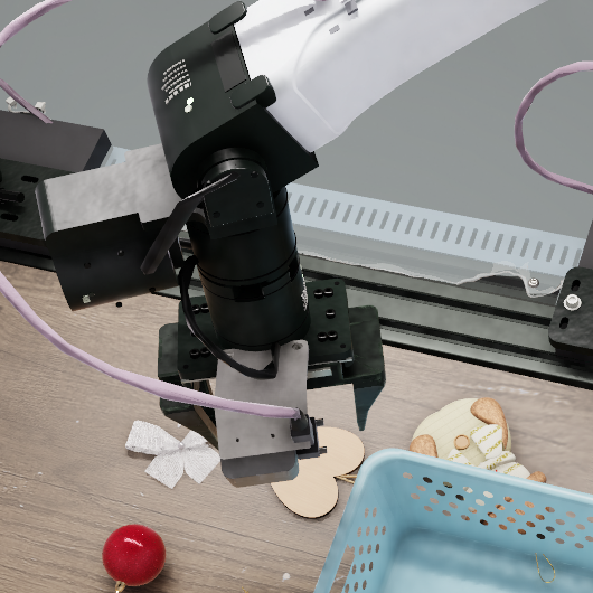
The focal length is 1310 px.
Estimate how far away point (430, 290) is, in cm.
104.9
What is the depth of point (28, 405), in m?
1.027
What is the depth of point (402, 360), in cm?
102.2
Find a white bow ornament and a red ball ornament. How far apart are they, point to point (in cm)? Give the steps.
White bow ornament: pixel (191, 460), depth ~ 99.2 cm
Red ball ornament: pixel (134, 563), depth ~ 91.6 cm
Difference across the image ~ 7.4 cm
Depth difference = 99.2 - 91.6 = 7.6 cm
Distance = sqrt(difference across the image**2 + depth difference**2) = sqrt(7.4**2 + 7.6**2) = 10.6 cm
